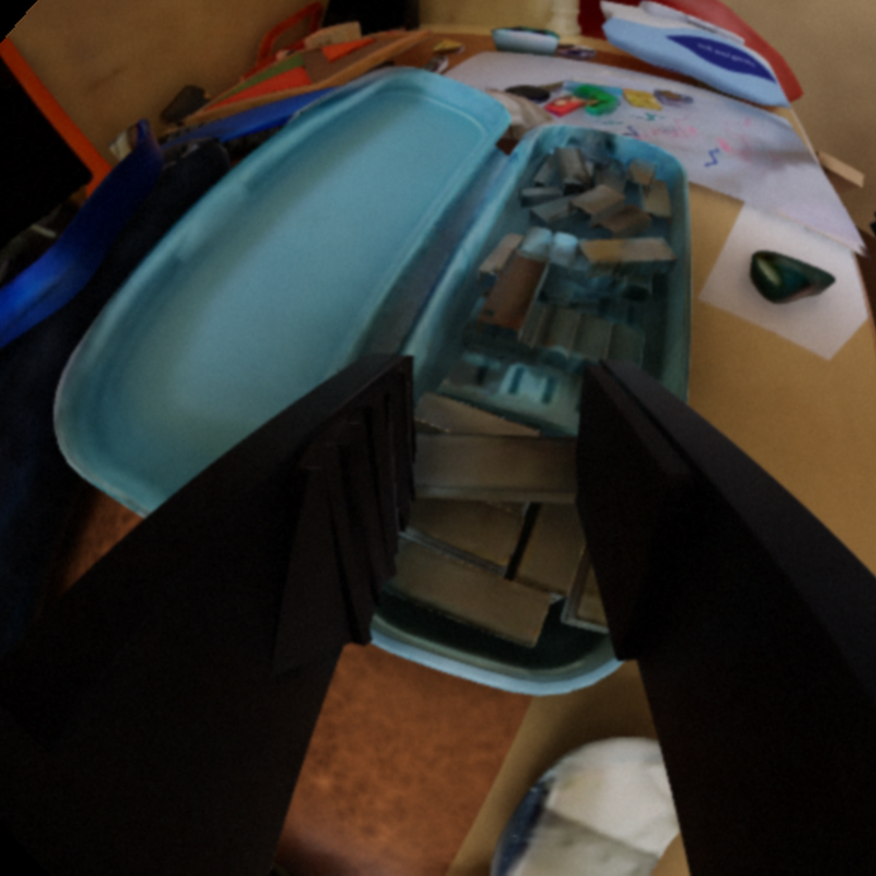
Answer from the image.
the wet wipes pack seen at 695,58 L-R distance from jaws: 15.3 cm to the right
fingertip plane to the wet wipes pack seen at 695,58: 24.5 cm
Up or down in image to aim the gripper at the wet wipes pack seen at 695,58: up
